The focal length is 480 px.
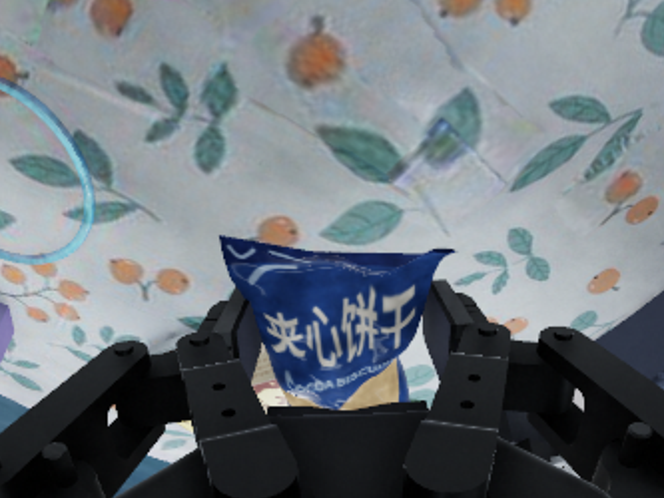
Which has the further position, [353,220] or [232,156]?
[353,220]

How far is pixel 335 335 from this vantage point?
14.6 cm

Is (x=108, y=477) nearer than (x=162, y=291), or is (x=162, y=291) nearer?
(x=108, y=477)

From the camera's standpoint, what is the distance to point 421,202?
24.2 cm

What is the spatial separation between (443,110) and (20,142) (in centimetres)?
21.0

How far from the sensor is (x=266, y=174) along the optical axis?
226 millimetres

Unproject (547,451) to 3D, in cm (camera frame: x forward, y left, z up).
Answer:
(48.6, -24.8, -23.7)

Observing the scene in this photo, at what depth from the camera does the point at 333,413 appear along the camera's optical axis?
8.8 centimetres

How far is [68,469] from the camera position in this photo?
71 millimetres

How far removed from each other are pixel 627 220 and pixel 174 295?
0.281 m

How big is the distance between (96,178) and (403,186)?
156 millimetres

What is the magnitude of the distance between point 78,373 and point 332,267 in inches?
2.87

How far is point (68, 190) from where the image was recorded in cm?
22.8

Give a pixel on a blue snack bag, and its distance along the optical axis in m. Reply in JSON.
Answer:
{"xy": [330, 315], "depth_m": 0.142}

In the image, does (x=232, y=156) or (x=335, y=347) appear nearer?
(x=335, y=347)

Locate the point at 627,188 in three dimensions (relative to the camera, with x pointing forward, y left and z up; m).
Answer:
(0.235, -0.167, 0.032)

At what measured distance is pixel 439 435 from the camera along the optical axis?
0.066m

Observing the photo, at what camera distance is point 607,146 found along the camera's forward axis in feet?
0.709
